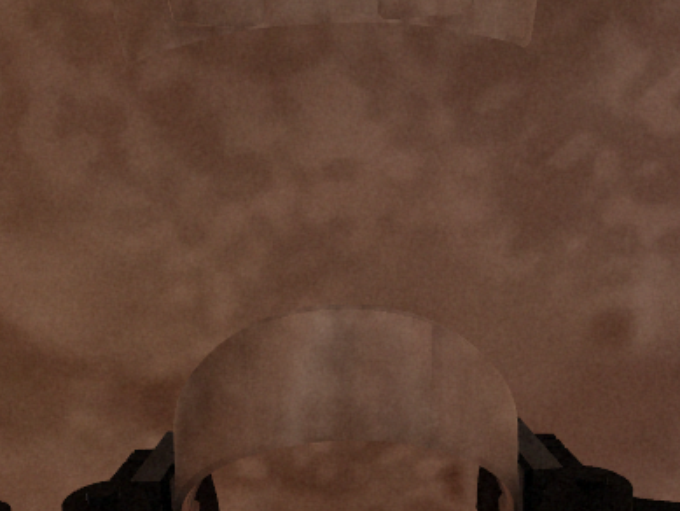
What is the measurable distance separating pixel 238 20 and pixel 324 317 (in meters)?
0.041

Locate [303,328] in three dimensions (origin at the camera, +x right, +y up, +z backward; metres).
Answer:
(-0.005, -0.010, -0.099)

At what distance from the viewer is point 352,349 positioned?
98mm

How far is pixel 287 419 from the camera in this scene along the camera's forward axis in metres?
0.097

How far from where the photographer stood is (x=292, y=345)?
0.099 m

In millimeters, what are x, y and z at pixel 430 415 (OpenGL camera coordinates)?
(13, -23, -98)

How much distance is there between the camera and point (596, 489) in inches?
4.03

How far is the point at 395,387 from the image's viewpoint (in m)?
0.097

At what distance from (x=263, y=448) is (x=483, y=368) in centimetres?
3.5

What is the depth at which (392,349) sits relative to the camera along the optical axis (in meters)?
0.099

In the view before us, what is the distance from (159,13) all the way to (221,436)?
0.192 feet

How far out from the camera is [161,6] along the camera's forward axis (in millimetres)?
92

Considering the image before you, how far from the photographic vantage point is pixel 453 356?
10.3 centimetres

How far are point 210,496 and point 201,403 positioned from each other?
0.133ft

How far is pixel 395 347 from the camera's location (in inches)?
3.89

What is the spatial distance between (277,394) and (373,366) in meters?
0.014

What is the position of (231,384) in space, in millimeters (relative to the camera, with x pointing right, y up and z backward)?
(-16, -19, -102)
